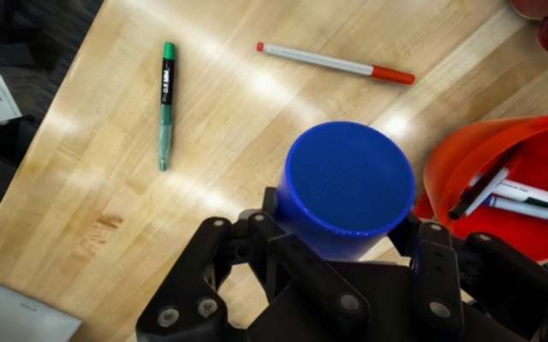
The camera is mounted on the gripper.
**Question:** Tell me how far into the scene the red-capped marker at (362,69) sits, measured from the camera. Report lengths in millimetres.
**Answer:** Its depth is about 221 mm.

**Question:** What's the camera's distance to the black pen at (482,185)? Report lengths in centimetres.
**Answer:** 19.9 cm, roughly.

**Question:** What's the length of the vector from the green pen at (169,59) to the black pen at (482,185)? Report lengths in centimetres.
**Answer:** Around 29.3 cm.

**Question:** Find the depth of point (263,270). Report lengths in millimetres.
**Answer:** Looks like 113 mm.

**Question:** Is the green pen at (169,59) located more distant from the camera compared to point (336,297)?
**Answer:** Yep.

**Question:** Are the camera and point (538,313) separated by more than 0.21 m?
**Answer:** Nope.

